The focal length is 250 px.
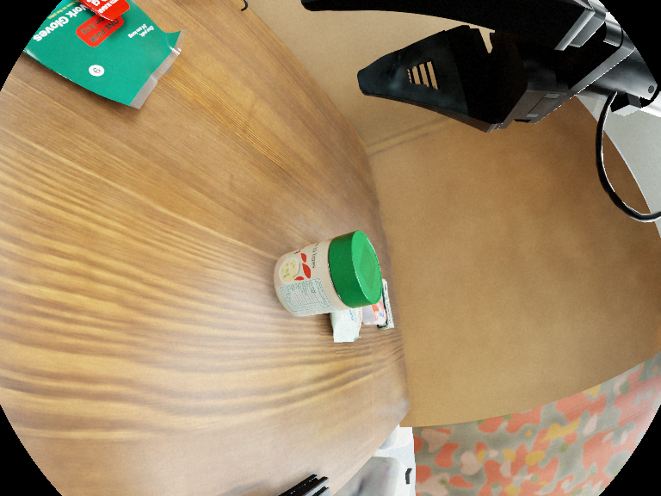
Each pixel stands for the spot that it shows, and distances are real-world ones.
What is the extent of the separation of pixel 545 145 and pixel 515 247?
0.324m

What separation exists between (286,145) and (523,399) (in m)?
0.668

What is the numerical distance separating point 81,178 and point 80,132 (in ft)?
0.115

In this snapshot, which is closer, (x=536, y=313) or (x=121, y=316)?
(x=121, y=316)

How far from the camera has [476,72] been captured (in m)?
0.099

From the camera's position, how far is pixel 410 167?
68.6 cm

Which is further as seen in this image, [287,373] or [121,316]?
[287,373]

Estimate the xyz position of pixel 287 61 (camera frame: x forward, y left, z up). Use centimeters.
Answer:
(41.7, 9.0, 38.6)

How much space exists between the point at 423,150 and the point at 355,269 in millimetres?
635

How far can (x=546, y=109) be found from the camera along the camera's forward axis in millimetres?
73

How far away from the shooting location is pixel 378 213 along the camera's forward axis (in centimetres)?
65.6

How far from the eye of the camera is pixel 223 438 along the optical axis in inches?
5.13

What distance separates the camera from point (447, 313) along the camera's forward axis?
1.714 feet

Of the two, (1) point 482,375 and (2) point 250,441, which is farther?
(1) point 482,375

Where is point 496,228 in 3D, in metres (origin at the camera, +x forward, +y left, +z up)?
(0.511, -0.396, 0.046)

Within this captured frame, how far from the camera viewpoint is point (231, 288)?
0.612ft

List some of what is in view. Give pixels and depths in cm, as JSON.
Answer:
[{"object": "jar", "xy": [306, 276], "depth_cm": 20.8}]

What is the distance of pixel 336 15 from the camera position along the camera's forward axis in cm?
38.3
